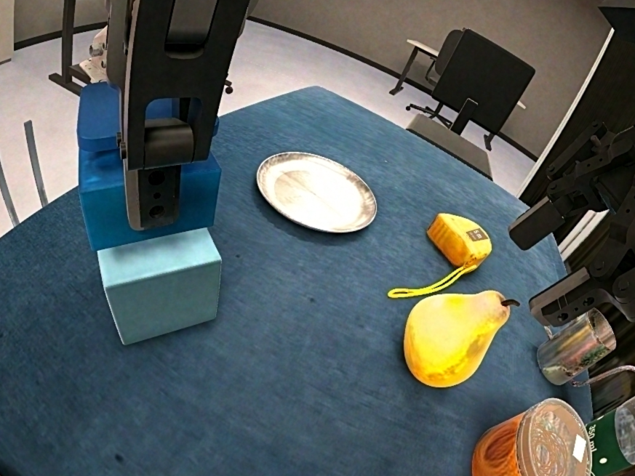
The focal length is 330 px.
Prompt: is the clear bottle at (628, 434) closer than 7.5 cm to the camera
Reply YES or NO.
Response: NO

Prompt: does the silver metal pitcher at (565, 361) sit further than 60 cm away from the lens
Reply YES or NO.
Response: NO

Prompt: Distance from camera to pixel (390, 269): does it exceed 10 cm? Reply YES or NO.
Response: YES

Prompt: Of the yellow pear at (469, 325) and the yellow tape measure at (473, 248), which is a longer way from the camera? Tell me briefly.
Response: The yellow tape measure.

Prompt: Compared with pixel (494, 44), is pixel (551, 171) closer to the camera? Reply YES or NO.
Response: YES

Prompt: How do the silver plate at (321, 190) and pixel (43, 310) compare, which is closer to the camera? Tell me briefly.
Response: Pixel (43, 310) is the nearer one.

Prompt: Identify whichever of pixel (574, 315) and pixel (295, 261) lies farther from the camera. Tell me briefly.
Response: Pixel (295, 261) is further.

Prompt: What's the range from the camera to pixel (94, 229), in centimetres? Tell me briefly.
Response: Roughly 11.5 cm from the viewpoint.

